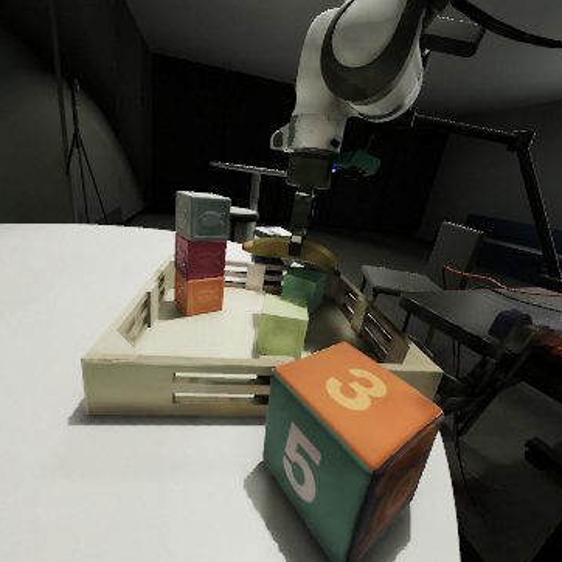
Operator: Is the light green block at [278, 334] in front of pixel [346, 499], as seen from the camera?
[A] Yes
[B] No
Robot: B
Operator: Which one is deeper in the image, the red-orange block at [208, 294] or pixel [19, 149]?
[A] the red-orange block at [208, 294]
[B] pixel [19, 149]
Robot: B
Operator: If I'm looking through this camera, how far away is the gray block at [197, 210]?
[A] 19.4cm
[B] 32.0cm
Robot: B
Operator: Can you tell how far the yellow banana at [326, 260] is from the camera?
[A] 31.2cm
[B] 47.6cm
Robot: B
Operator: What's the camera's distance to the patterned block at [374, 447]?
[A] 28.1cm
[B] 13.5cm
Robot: B
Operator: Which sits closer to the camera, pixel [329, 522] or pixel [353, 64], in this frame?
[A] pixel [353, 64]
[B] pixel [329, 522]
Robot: B
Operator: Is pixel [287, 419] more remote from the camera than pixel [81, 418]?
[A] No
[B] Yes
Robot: A
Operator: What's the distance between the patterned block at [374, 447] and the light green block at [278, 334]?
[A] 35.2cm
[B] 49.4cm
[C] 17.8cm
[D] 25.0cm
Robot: C
